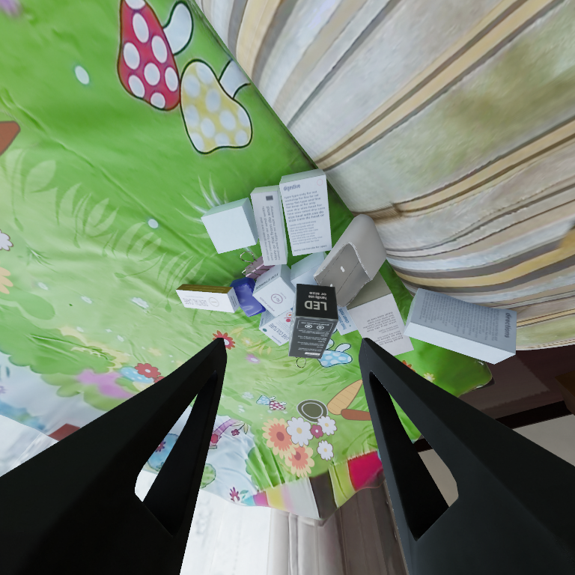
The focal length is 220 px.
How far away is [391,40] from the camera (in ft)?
0.368

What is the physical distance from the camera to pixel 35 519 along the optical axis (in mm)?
33

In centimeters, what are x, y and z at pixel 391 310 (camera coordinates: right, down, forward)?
(11.1, 2.4, 23.9)

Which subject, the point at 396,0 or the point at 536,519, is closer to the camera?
the point at 536,519

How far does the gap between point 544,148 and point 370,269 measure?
0.134 metres

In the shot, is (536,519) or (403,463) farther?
(403,463)

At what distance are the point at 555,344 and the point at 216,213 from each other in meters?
0.390

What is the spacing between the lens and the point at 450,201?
16.2 centimetres

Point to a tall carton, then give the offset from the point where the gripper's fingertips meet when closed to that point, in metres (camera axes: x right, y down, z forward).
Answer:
(497, 341), offset (0.180, 0.018, 0.087)

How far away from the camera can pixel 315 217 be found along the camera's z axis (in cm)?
19.6

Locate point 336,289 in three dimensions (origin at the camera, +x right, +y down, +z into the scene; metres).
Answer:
(0.052, 0.002, 0.236)

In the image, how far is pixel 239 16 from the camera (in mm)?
137

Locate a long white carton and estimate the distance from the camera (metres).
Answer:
(269, 234), 0.221 metres

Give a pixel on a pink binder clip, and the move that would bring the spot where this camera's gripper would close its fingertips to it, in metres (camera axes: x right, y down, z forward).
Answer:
(255, 270), offset (-0.039, -0.048, 0.153)

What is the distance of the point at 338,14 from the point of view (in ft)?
0.373

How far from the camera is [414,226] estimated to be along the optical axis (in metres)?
0.186

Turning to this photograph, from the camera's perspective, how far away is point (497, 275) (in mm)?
185

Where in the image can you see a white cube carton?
(233,222)

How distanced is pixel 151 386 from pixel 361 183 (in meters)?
0.188

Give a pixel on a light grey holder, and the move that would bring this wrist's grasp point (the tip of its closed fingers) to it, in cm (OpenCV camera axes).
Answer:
(363, 236), offset (6.7, -7.5, 9.6)

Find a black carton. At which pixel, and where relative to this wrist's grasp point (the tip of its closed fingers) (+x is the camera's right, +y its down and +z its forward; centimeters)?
(310, 307), offset (1.8, -1.1, 8.9)

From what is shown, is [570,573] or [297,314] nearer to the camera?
[570,573]

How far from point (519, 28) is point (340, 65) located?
0.078 m
